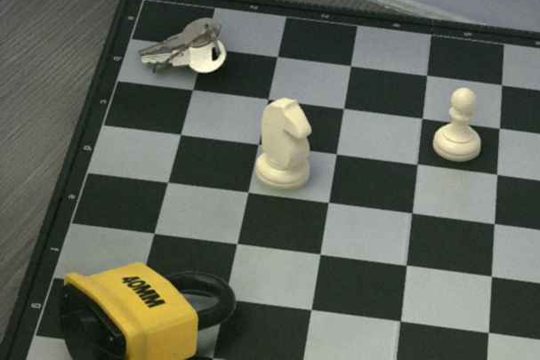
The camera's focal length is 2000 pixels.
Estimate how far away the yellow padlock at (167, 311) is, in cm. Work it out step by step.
Physical size ≈ 6.8 cm
Edge pixels: (59, 311), (233, 311)
Size in the image = 233 - 59 = 174 px
Depth = focal length · physical size / size in the image = 2000 · 6.8 / 174 = 78.2 cm
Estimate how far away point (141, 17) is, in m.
0.970
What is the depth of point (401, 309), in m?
0.816
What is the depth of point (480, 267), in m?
0.842
